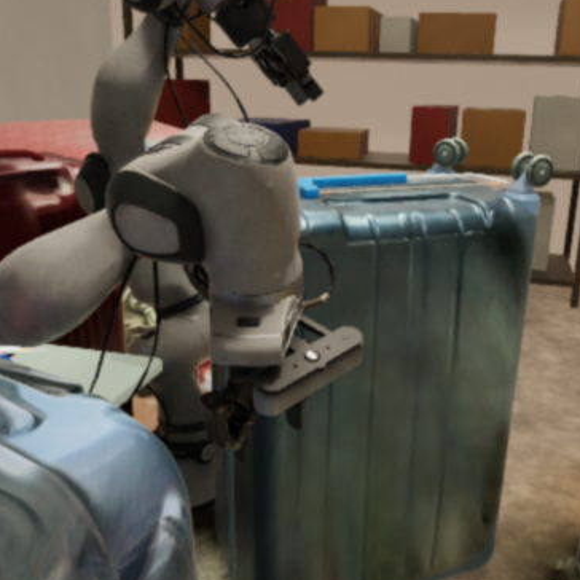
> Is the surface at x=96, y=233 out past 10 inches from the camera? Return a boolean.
True
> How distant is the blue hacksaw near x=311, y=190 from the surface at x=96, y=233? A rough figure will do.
13 inches.
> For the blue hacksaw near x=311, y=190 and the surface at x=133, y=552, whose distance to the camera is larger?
The blue hacksaw near x=311, y=190.
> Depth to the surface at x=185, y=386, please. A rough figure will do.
53 inches.
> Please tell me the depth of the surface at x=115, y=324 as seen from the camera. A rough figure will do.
61 inches.
